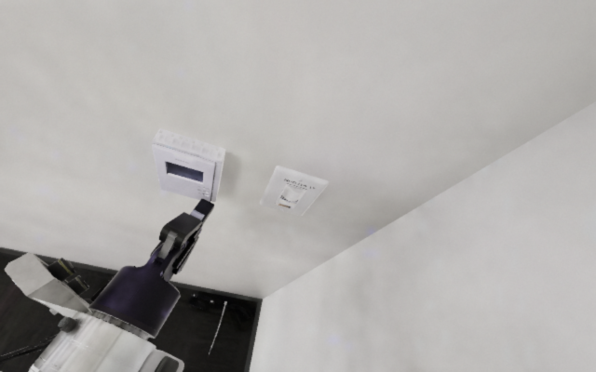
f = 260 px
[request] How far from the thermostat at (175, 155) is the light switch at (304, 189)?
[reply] 17.6 centimetres or so.
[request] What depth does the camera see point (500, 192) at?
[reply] Somewhere near 27.5 centimetres.
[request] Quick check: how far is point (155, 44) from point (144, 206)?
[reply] Around 38.0 centimetres.
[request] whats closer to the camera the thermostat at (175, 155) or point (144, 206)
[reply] The closer one is the thermostat at (175, 155).
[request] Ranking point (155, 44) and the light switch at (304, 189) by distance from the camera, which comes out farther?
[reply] The light switch at (304, 189) is deeper.
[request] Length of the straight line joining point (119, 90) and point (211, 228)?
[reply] Just about 35.0 centimetres.
